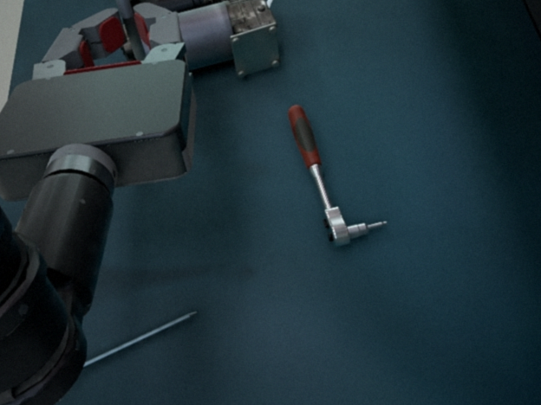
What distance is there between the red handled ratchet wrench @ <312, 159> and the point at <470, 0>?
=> About 37.9cm
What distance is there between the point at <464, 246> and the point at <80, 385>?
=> About 44.8cm
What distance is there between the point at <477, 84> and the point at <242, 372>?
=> About 48.4cm
